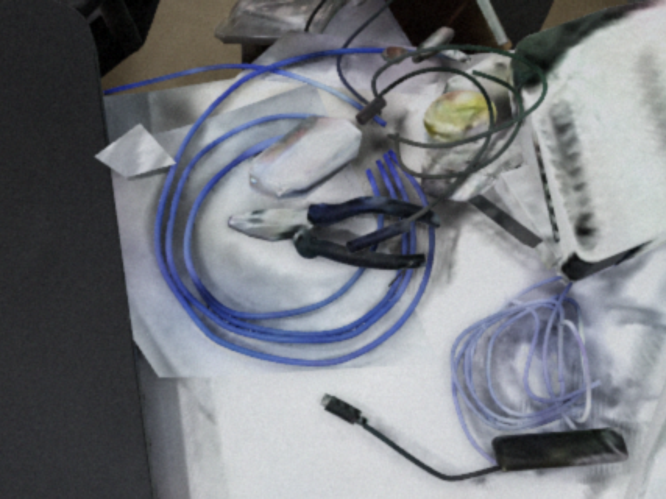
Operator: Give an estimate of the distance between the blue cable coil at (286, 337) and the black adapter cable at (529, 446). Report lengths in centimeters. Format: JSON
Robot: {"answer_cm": 19.4}
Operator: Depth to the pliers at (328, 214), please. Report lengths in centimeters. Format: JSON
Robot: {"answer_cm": 65.8}
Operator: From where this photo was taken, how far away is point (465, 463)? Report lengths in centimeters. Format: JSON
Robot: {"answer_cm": 60.6}
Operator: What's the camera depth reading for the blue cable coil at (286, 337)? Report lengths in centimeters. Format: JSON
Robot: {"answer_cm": 62.4}
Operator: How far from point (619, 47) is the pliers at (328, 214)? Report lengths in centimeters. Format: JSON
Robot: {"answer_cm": 29.1}
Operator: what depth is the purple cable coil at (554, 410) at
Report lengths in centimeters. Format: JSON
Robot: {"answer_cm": 61.4}
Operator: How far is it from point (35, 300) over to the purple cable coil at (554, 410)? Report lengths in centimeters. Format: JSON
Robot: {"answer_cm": 38.9}
